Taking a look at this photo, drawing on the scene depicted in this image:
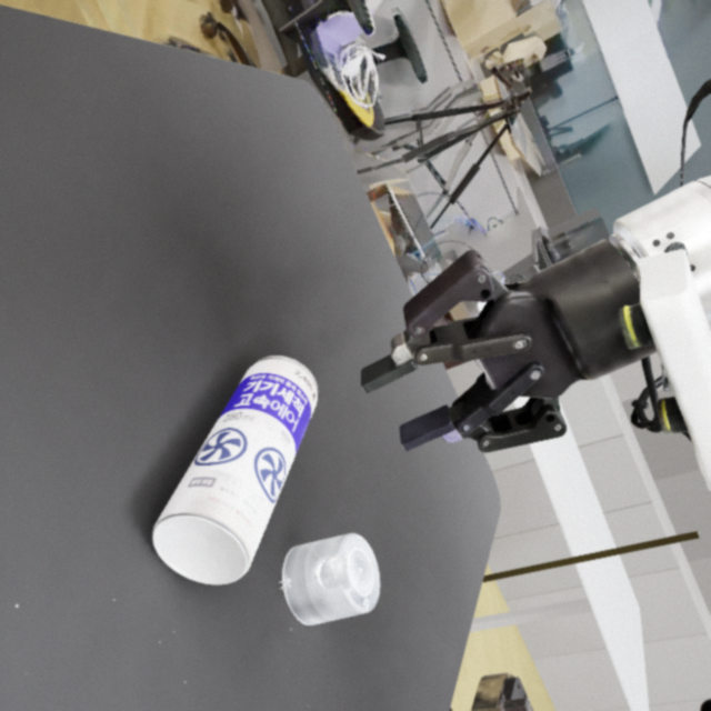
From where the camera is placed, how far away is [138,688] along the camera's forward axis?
1.123 ft

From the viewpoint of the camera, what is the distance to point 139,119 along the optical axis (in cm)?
52.0

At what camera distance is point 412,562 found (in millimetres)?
664

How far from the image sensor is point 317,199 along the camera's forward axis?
777mm

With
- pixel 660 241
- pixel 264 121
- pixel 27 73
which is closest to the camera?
pixel 660 241

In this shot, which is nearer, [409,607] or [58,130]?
[58,130]

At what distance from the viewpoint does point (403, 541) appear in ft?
2.18

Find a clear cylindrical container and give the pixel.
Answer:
(320, 564)

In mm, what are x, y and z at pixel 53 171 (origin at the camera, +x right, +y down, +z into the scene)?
(-197, -120, 419)

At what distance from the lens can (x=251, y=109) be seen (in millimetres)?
707

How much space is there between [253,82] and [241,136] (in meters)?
0.11

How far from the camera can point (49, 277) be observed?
386 millimetres

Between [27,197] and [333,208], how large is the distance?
464 mm

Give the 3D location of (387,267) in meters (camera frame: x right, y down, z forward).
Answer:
(0.045, -0.125, 0.909)

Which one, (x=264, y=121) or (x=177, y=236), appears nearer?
(x=177, y=236)

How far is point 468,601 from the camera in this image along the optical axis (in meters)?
0.75

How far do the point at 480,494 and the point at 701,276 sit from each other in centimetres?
62.8

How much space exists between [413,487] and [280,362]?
312 millimetres
